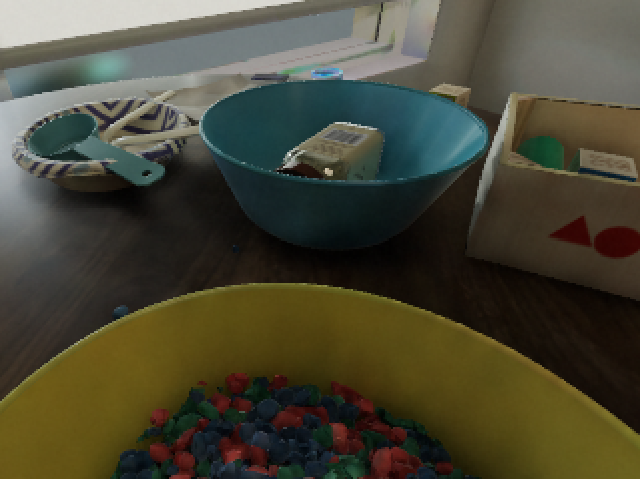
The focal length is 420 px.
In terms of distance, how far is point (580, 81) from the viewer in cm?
156.2

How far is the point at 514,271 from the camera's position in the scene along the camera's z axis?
0.282 meters

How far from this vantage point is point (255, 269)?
254 mm

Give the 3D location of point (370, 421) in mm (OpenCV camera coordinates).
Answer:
(13, 60, 144)

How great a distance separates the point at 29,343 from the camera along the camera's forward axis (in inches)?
7.25

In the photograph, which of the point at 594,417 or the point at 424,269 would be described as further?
the point at 424,269

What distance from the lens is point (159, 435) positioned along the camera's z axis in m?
0.135

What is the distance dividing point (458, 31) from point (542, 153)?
1.436m

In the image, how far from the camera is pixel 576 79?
156.7cm

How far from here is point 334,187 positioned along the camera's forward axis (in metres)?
0.211

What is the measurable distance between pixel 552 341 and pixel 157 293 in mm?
204

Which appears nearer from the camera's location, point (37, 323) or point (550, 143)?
point (37, 323)

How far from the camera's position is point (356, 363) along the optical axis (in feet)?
0.497

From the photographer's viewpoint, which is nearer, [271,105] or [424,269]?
[424,269]

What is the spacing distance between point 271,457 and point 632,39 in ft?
5.560

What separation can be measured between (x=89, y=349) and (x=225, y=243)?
161 millimetres

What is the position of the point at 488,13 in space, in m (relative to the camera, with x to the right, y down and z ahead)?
(0.531, -0.787, 1.644)
